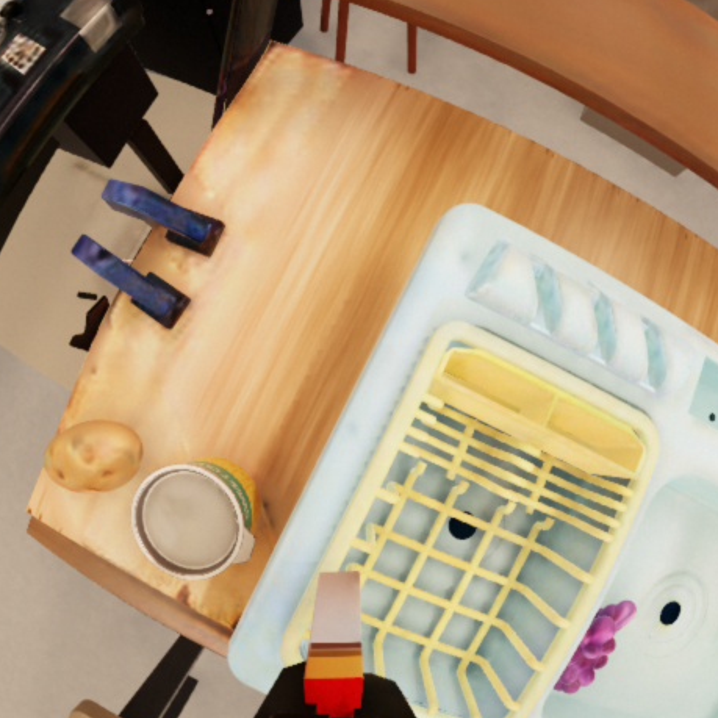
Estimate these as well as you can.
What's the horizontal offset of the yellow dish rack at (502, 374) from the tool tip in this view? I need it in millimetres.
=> right: 73
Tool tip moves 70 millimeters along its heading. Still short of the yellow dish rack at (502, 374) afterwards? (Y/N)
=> Y.
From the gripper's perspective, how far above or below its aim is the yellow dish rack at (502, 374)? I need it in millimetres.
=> up: 100
